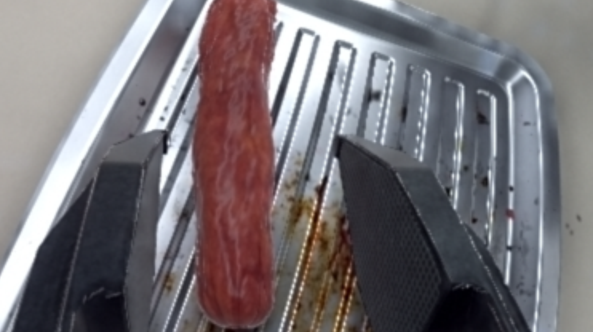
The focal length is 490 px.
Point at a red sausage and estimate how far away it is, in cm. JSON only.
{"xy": [235, 227], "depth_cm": 9.8}
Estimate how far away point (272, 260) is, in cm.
10.2
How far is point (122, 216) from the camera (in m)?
0.06
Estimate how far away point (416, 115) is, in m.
0.14
